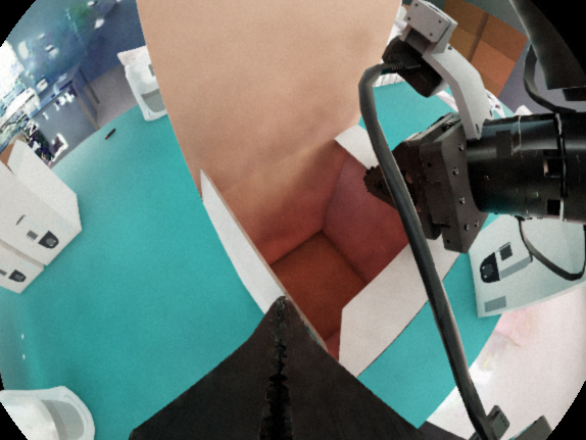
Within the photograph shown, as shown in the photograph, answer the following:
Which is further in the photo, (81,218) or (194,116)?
(81,218)

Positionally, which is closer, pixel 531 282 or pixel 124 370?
pixel 531 282

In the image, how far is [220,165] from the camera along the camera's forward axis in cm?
13.9

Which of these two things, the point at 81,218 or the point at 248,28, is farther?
the point at 81,218

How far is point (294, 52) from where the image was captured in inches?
4.01

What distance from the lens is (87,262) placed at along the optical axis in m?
0.37

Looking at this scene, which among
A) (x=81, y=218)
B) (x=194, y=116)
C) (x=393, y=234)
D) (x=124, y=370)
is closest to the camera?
(x=194, y=116)

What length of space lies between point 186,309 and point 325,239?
0.27 meters

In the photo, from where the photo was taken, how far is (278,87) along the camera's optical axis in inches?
4.60

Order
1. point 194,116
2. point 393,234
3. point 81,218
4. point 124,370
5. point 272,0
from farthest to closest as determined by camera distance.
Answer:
point 81,218 → point 124,370 → point 393,234 → point 194,116 → point 272,0

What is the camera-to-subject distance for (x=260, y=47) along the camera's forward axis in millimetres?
88

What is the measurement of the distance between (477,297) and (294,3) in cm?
51.4

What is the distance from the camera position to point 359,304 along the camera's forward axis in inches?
5.01

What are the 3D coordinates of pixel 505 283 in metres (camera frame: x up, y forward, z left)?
(-0.105, 0.268, -0.365)

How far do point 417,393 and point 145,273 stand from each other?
0.53 metres

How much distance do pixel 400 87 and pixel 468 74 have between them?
0.77 m

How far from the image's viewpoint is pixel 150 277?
363mm

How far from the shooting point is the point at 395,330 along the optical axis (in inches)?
4.70

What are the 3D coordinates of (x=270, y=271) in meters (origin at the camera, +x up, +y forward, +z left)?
(-0.022, 0.098, 0.010)

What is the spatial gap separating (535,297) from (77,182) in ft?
3.54

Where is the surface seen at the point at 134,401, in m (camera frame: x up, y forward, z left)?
(-0.318, 0.248, 0.276)

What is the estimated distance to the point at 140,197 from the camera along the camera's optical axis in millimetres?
447

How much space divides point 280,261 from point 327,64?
30.1 centimetres
